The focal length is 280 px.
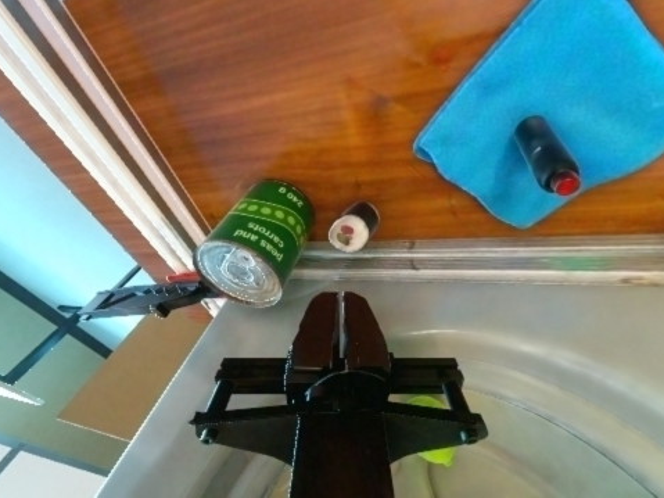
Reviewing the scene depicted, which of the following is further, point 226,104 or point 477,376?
point 226,104

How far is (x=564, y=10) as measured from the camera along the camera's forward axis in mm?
122

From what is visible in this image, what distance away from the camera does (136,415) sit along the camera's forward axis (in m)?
0.400

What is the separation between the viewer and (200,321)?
449 millimetres

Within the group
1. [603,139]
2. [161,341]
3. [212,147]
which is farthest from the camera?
[161,341]

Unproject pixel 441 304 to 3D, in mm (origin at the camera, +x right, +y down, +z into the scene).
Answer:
(76, 38, 190)

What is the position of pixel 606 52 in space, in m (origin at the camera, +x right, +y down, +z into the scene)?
(0.130, -0.093, 0.127)

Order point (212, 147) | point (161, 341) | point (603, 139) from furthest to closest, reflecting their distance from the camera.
point (161, 341)
point (212, 147)
point (603, 139)

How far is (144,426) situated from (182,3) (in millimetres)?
256

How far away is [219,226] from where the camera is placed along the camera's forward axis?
19.1 centimetres

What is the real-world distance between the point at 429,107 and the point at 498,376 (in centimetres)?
17.3

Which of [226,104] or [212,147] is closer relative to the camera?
[226,104]

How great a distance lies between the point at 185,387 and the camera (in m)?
0.190

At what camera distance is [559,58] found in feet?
0.437

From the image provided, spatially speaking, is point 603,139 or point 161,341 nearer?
point 603,139

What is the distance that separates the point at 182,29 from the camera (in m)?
0.174

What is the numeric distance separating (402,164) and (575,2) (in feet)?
0.352

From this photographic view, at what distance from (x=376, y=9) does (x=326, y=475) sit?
20.0 centimetres

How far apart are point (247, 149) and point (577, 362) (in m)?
0.253

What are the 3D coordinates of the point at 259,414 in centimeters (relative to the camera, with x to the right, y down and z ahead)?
(-2.4, 5.5, 9.4)

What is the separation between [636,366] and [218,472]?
0.225 m

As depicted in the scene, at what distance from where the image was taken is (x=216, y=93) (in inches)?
7.67

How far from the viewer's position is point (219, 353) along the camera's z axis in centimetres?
20.4
